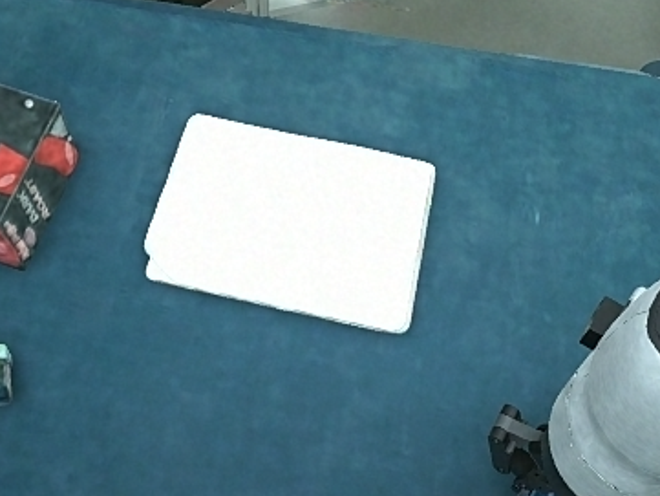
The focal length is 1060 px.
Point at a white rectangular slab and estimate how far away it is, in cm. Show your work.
Position in the image: (229, 237)
Edges: (162, 193), (422, 250)
Apparent span = sqrt((422 - 162)^2 + (250 - 193)^2) = 266 px
Real span: about 22.0 cm
Distance from the camera = focal length * real span / apparent span = 1060 * 22.0 / 266 = 87.7 cm
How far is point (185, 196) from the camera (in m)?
0.880
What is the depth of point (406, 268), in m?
0.872
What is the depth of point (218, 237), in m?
0.866
